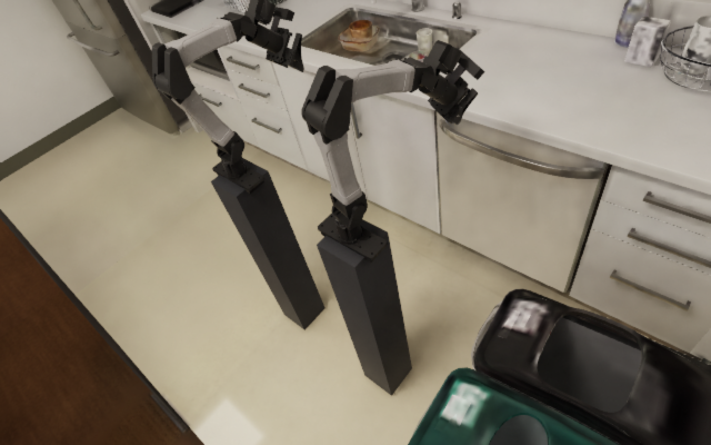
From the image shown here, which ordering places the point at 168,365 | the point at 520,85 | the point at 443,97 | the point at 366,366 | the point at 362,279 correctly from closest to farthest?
the point at 443,97
the point at 362,279
the point at 520,85
the point at 366,366
the point at 168,365

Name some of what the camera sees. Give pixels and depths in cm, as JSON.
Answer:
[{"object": "dishwasher door", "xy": [516, 201], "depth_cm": 165.7}, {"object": "black bin lid", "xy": [519, 327], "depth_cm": 117.1}]

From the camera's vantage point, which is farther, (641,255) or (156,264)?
(156,264)

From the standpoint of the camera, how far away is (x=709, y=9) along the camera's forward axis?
141.4 centimetres

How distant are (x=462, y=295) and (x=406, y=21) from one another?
4.224ft

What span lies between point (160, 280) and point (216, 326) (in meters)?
0.492

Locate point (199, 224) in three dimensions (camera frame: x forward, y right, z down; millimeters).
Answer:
(2642, -924, 10)

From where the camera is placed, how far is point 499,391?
109.2 cm

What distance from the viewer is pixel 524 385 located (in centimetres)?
108.4

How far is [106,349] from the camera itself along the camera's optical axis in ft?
7.076

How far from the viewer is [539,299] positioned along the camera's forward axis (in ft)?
3.982

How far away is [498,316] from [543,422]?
0.977 ft

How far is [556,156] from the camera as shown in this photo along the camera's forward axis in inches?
55.47

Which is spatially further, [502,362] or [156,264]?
[156,264]

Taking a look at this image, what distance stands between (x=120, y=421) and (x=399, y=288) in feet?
4.382

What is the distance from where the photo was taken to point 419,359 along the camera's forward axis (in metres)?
1.856

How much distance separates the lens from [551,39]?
1.712 metres

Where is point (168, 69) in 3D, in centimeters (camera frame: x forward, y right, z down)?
(112.1, -47.0, -38.4)
